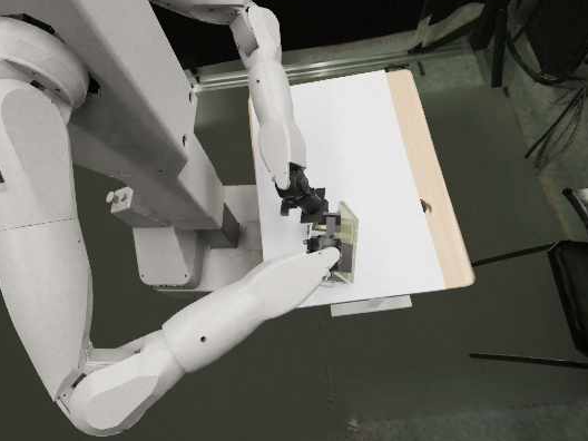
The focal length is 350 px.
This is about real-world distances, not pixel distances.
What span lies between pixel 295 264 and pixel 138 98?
400 millimetres

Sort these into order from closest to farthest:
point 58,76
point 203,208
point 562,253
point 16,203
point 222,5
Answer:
point 16,203 → point 58,76 → point 222,5 → point 203,208 → point 562,253

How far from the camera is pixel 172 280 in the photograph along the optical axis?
136.8 centimetres

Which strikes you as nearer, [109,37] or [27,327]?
[27,327]

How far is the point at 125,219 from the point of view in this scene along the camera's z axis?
126.2 centimetres

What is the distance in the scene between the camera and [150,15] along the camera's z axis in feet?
2.097

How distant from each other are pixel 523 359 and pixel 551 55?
1488mm

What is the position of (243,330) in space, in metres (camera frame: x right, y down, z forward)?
(-0.089, 0.187, 0.580)

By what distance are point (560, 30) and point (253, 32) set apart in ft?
5.418

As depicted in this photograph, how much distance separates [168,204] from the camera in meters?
1.017

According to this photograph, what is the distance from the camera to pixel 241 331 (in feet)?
1.897

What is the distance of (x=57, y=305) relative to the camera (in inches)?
18.57

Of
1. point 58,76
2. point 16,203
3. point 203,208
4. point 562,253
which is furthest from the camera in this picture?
point 562,253

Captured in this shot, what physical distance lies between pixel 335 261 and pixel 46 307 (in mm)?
454

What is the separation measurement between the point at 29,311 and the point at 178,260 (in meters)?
0.896

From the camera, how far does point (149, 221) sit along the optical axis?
1270mm

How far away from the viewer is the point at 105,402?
0.492m

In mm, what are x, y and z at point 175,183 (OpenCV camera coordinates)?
(-312, -95, 895)

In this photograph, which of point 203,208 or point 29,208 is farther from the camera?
point 203,208

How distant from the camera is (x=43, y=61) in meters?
0.483

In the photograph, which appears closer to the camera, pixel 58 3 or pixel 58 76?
pixel 58 3

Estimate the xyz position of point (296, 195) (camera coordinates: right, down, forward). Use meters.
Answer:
(0.002, -0.059, 0.850)

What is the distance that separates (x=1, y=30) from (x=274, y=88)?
537 mm
